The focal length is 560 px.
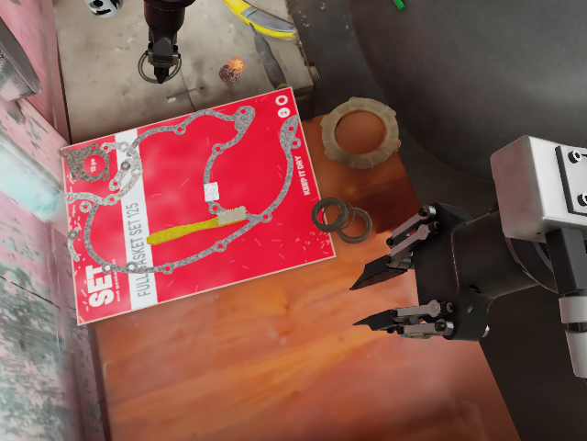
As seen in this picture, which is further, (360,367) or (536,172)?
(360,367)

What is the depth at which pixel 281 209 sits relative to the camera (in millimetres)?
647

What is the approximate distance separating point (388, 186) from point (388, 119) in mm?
87

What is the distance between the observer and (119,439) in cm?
57.8

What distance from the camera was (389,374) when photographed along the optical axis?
1.886 feet

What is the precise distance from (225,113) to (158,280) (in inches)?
8.82

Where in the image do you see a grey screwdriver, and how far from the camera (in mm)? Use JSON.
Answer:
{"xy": [279, 77], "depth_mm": 787}

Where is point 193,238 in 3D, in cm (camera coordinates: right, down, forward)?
(-11.5, 2.1, 64.5)

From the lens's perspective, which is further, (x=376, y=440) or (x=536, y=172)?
(x=376, y=440)

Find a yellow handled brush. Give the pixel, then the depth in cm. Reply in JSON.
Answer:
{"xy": [164, 234], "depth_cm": 64.2}

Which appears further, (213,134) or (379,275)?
(213,134)

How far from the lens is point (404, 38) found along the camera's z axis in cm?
69.3

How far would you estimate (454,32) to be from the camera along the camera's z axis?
0.651 metres

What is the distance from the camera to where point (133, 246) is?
0.649 m

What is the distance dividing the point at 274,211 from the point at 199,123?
0.511 ft

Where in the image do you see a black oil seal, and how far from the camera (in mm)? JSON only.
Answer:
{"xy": [328, 200], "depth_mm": 631}

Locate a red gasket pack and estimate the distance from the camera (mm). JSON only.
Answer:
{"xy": [116, 197], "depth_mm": 672}

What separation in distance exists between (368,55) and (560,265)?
643mm

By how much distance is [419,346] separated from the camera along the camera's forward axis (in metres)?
0.582

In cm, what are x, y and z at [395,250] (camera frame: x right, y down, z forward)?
(7.3, 2.1, 39.7)

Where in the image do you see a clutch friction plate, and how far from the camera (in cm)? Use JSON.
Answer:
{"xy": [343, 112], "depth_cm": 68.5}

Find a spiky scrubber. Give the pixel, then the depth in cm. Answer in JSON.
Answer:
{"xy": [235, 62], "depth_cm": 81.3}

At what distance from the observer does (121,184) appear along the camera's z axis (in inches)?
26.74
